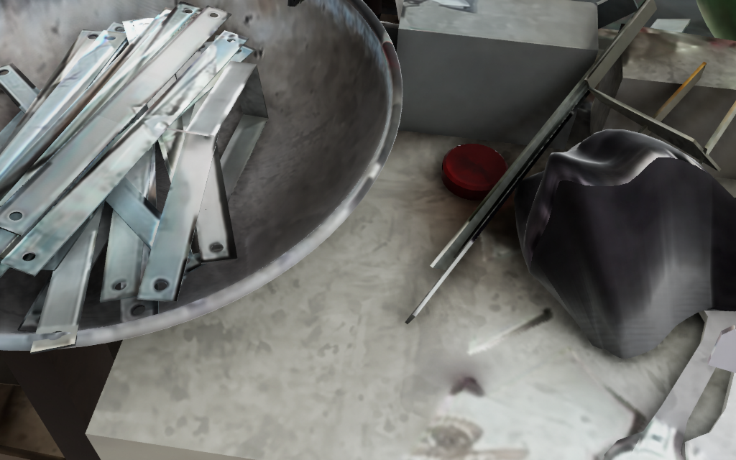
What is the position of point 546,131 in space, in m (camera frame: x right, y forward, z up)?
(0.109, 0.444, 0.061)

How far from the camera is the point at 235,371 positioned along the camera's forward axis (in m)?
0.392

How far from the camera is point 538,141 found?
44.3cm

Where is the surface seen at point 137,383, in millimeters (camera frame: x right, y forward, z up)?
(-122, 385, -82)

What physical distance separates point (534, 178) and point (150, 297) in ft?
0.755

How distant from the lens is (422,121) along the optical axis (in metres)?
0.511

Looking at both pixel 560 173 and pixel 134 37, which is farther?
pixel 134 37

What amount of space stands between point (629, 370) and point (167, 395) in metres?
0.252

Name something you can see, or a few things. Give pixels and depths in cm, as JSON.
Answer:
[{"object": "black curved shell", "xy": [669, 232], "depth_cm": 37.5}, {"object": "steel bar", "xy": [514, 187], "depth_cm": 42.4}]

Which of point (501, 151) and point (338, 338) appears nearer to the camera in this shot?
point (338, 338)

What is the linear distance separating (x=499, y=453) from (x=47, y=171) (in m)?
0.277

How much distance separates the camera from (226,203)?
398mm

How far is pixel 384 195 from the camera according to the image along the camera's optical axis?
18.85 inches

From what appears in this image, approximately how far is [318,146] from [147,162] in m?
0.108

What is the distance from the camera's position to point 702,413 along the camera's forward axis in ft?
1.271

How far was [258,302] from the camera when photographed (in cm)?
42.1

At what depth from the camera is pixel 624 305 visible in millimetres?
377

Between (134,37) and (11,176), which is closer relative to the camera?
(11,176)
